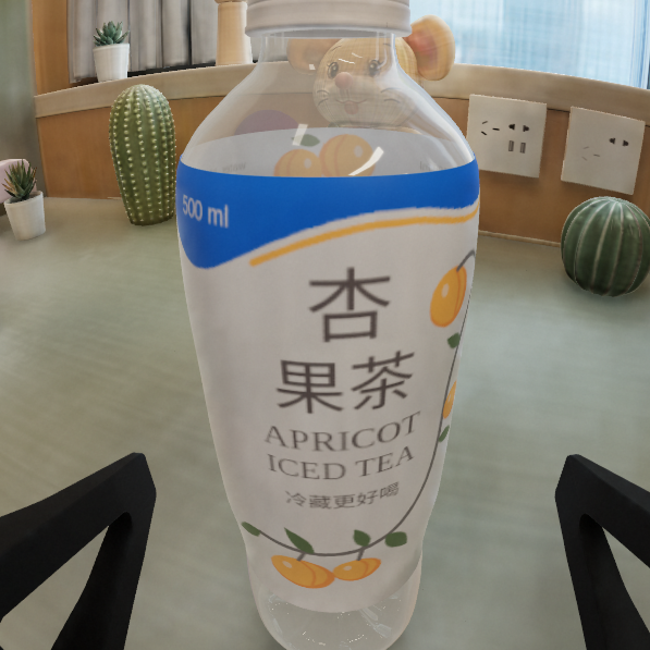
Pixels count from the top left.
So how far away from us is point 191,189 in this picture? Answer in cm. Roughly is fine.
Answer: 8
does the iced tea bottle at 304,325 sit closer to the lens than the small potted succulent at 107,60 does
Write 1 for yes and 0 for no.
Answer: 1
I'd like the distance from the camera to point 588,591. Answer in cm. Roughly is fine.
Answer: 8
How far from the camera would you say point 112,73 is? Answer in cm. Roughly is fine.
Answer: 65
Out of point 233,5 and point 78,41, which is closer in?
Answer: point 233,5
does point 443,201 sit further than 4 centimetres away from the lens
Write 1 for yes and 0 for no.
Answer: 1
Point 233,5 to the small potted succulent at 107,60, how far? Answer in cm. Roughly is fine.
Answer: 22
